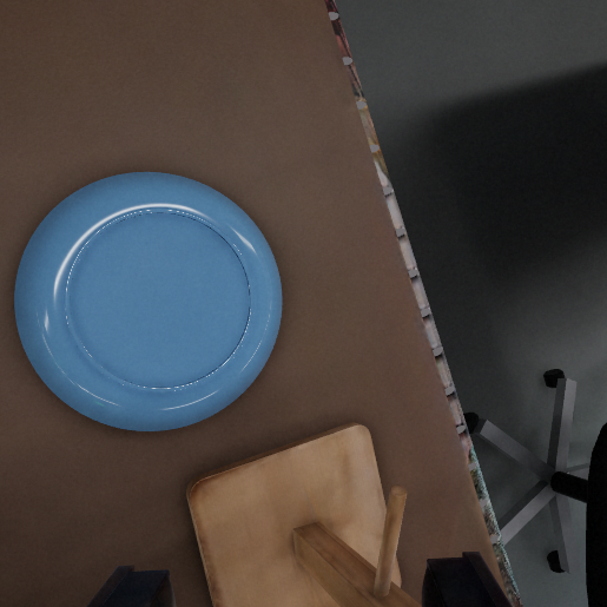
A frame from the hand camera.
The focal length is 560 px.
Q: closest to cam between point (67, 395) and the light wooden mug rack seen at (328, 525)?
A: The nearer one is point (67, 395).
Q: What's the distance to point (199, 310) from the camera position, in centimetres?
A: I'd estimate 41.5cm.
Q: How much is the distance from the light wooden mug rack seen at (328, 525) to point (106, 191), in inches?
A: It's about 12.4in.
